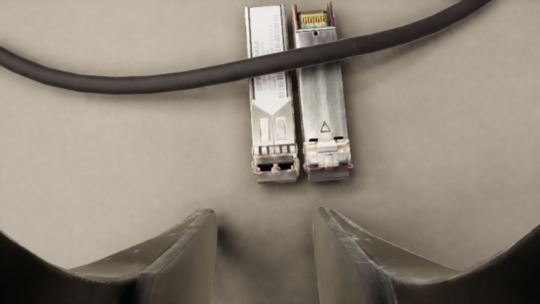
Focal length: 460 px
What forward advance puts the fingertips level with the silver transceiver module at column 278, row 137 in centimeters? Roughly is fine.
Answer:
Estimated 2 centimetres.
How far is point column 402, row 83 from where the picture was taken in centimeters? Roughly is fine.
Answer:
Roughly 15 centimetres.
How far forward must the end effector still travel before its fingertips draw even with the black cable at column 304, row 58 in centimeters? Roughly is fine.
Answer:
About 3 centimetres, forward only.
How far is the fingertip position from point column 222, row 199 in centimeters? Roughly is fine.
Answer:
2 centimetres, roughly.
Check the distance from my fingertips to point column 371, row 10. Report lengths in centimeters. Roughly is fine.
Answer:
8 centimetres from the fingertips.
